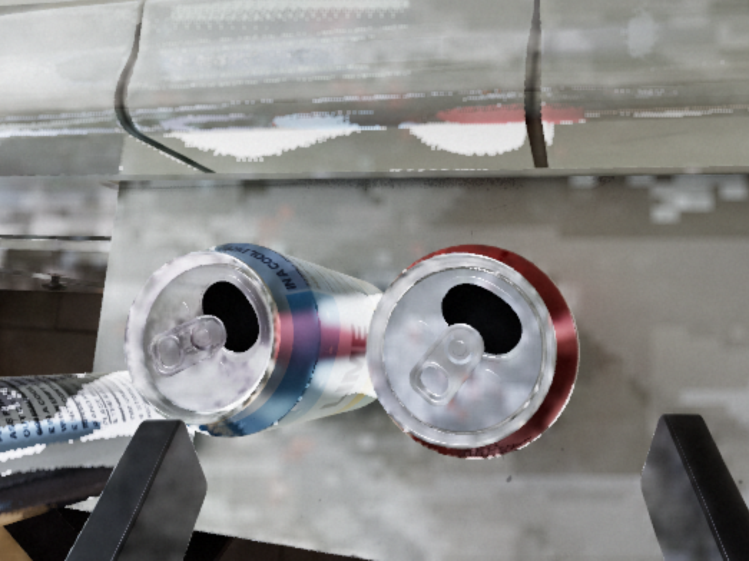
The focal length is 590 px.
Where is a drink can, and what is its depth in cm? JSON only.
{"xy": [231, 359], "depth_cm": 18.3}
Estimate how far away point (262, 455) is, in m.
0.303
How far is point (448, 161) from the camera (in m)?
0.239
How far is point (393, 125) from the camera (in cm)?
20.5
